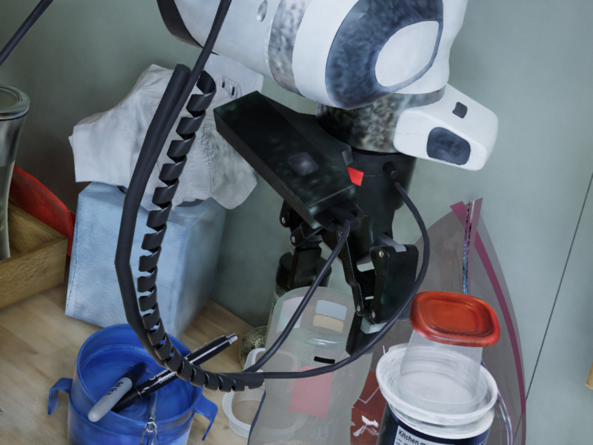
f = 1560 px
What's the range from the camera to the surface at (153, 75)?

1.46 meters

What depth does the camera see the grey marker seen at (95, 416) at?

1.21 meters

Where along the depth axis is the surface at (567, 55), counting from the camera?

1.23 meters

